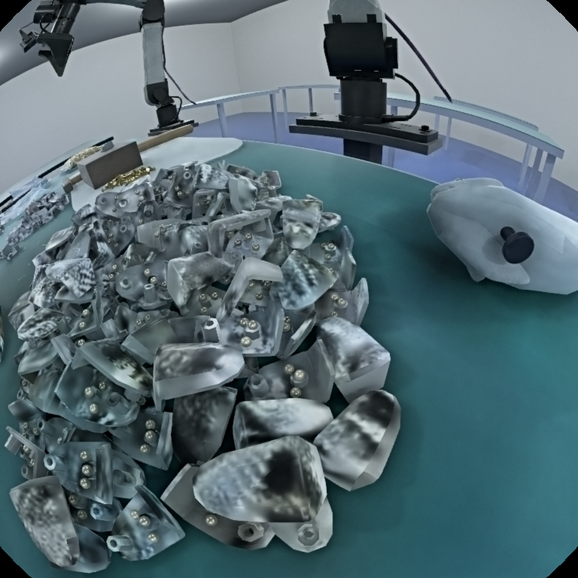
depth separation the surface at column 193, row 411 to the gray cap at column 248, row 199: 71 mm.
more remote of the surface at column 45, row 305 and the surface at column 275, row 229: The surface at column 275, row 229.
measured depth of the surface at column 110, row 171: 274 mm.
the surface at column 425, row 273 camera depth: 111 mm.
Euclidean distance the surface at column 425, row 273 to the gray cap at column 248, row 199: 97 mm.
